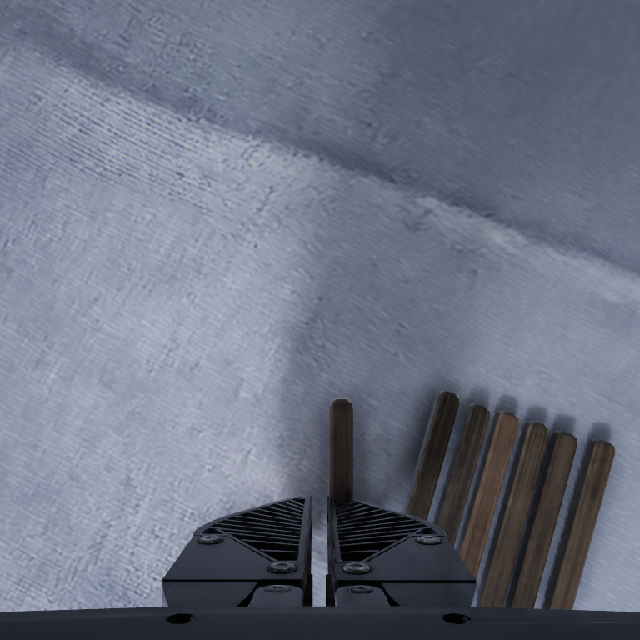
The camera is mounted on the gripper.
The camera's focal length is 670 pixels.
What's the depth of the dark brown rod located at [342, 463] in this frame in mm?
It's about 178 mm away.
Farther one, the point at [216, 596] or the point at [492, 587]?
My answer is the point at [492, 587].
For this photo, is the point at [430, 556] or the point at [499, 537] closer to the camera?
The point at [430, 556] is the nearer one.
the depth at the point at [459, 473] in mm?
Estimated at 190 mm.
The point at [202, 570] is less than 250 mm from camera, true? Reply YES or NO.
YES.
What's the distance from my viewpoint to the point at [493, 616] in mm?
Looks like 60 mm.
